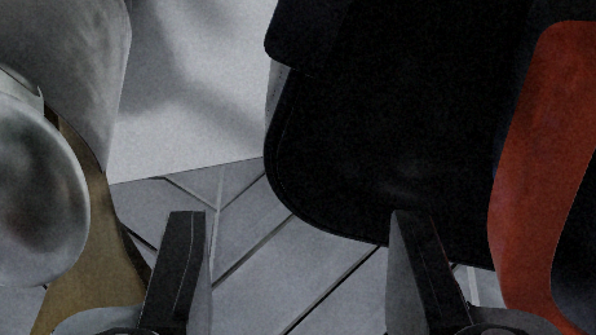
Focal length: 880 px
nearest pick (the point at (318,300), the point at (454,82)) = point at (454,82)
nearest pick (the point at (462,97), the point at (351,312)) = point at (462,97)
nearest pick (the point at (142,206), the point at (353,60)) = point at (353,60)
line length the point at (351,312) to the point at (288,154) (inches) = 10
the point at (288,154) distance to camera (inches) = 9
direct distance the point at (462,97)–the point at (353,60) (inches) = 1
